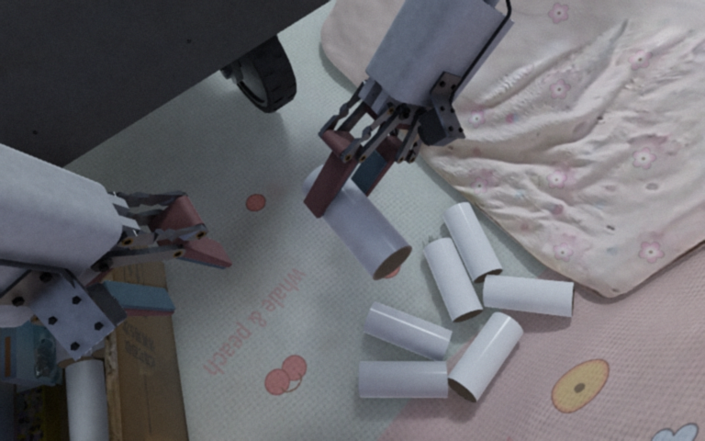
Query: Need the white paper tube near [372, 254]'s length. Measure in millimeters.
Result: 78 millimeters
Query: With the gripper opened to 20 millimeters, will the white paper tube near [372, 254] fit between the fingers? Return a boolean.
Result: False
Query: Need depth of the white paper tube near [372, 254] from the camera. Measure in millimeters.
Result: 393 millimeters
